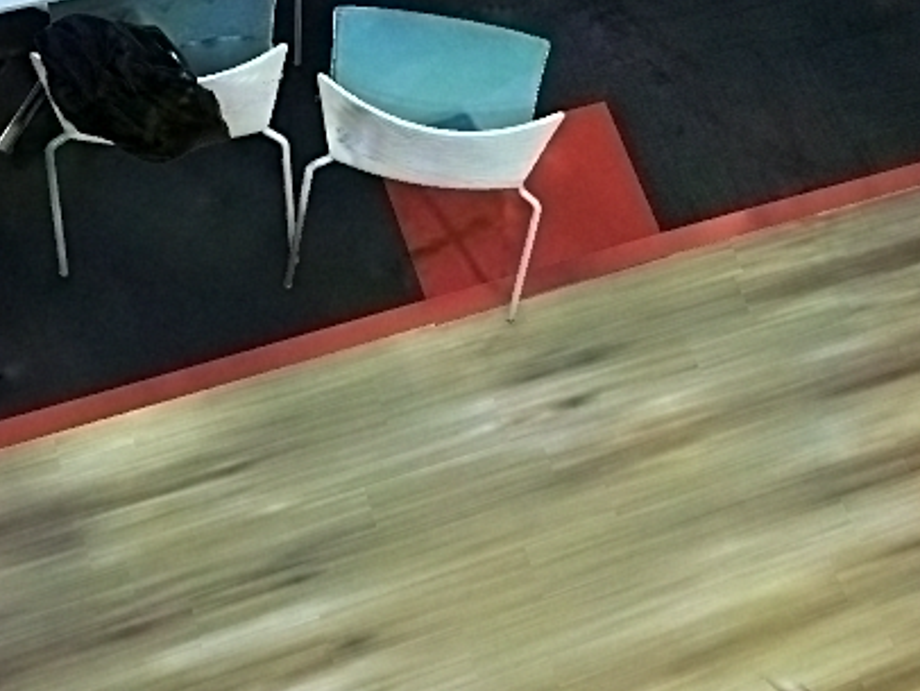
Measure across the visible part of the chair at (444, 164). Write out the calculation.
True size ≈ 39.4 cm
Edges: (328, 145), (525, 178)
Apparent size = √((525 - 328)² + (178 - 145)²) = 200 px
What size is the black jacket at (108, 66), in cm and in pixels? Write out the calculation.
True size ≈ 32.8 cm
Edges: (67, 15), (181, 157)
Apparent size = √((181 - 67)² + (157 - 15)²) = 182 px
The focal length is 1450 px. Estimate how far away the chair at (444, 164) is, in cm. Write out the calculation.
Distance from the camera = focal length · true size / apparent size = 1450 · 39.4 / 200 = 285.6 cm
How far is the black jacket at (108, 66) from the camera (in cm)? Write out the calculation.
Distance from the camera = focal length · true size / apparent size = 1450 · 32.8 / 182 = 261.3 cm
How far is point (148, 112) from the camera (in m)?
2.509
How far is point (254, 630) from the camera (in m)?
2.945
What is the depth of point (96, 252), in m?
3.262
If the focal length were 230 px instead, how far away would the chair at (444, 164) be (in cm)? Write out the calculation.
Distance from the camera = focal length · true size / apparent size = 230 · 39.4 / 200 = 45.3 cm
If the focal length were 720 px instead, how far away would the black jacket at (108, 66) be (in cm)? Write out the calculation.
Distance from the camera = focal length · true size / apparent size = 720 · 32.8 / 182 = 129.8 cm
